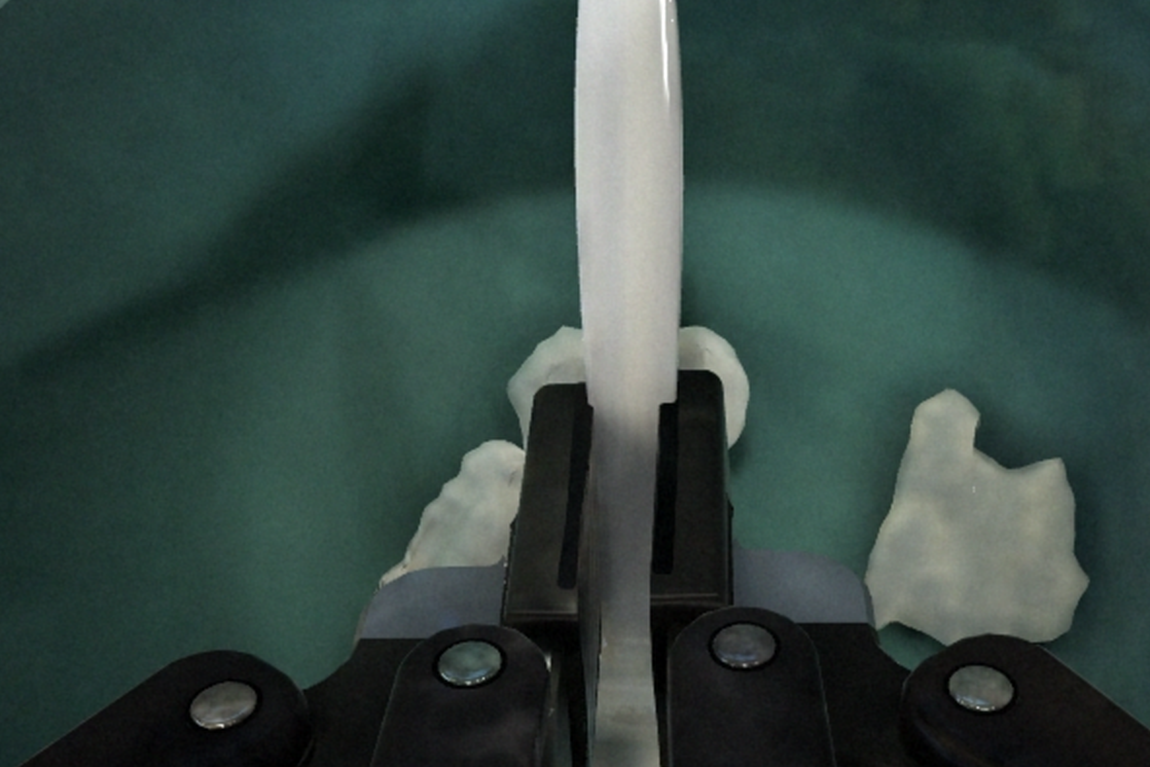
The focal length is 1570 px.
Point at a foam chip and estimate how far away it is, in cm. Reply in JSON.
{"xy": [973, 534], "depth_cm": 20.1}
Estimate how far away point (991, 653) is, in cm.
12.2
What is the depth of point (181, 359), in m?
0.197
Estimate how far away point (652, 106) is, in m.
0.146
